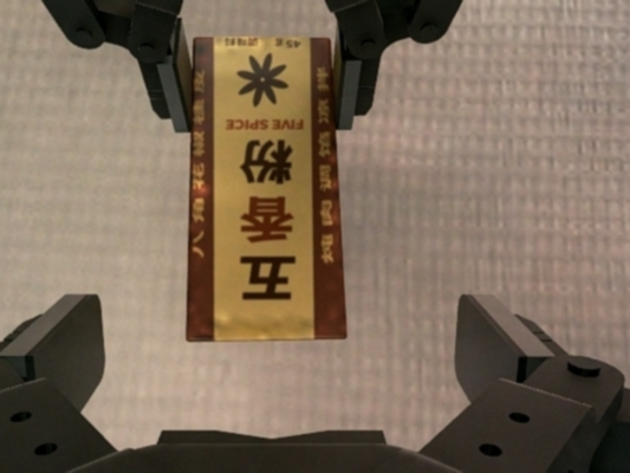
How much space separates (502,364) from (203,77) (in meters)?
0.15

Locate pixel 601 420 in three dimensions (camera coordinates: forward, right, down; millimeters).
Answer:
(84, 40, 26)

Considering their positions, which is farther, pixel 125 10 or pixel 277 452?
pixel 125 10

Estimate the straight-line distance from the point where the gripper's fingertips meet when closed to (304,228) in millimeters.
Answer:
68

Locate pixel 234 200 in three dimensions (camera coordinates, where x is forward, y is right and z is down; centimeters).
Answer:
(21.2, -2.9, -1.3)

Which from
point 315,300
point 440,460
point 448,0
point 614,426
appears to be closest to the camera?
point 440,460

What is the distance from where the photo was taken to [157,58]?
0.19m

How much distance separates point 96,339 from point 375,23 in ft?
0.39

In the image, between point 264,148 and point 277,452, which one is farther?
point 264,148

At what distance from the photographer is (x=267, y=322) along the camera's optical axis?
20.5 cm

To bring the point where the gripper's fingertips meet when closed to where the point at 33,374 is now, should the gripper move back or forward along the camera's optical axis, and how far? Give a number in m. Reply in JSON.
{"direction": "back", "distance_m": 0.045}

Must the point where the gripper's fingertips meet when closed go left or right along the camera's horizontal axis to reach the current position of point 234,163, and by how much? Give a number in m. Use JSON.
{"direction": "left", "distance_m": 0.020}

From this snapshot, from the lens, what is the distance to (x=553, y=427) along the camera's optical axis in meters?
0.07

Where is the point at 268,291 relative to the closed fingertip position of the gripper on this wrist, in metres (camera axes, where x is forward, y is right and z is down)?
(0.059, -0.007, -0.002)

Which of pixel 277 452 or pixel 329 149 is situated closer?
pixel 277 452

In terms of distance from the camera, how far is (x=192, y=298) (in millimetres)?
205

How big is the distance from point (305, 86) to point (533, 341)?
13.9 centimetres

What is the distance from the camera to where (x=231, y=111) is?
8.57 inches

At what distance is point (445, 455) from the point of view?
0.07 meters

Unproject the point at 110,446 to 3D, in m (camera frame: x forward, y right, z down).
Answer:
(0.066, -0.023, 0.024)

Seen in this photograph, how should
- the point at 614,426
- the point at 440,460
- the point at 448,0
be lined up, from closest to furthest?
the point at 440,460, the point at 614,426, the point at 448,0

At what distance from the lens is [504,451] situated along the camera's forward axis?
6.7 cm

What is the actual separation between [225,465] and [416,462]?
25 mm

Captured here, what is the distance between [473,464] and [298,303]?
0.14m

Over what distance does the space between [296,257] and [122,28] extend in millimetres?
94

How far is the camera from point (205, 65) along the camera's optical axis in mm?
220

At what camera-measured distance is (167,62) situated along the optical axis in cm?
19.1
